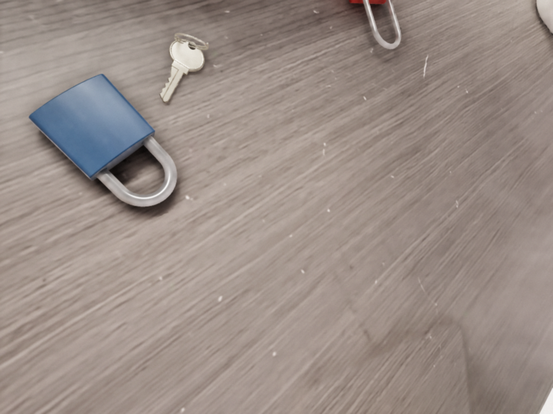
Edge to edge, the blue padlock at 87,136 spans 1.5 inches.
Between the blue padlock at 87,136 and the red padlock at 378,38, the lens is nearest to the blue padlock.
